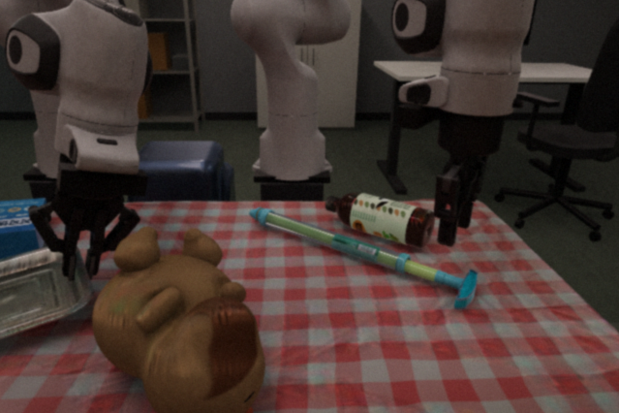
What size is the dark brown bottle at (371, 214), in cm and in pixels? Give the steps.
Physical size ≈ 17.7 cm
Endpoints: (334, 204), (432, 231)
Size in pixels = √((432 − 334)² + (231 − 204)²) = 102 px
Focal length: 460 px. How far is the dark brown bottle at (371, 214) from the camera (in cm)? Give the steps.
Depth = focal length × physical size / size in pixels = 460 × 17.7 / 102 = 79.8 cm
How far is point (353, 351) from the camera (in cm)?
53.0
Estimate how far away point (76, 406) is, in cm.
45.1
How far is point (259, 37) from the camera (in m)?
0.882
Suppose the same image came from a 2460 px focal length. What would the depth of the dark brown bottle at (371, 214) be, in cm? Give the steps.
Depth = focal length × physical size / size in pixels = 2460 × 17.7 / 102 = 426.9 cm
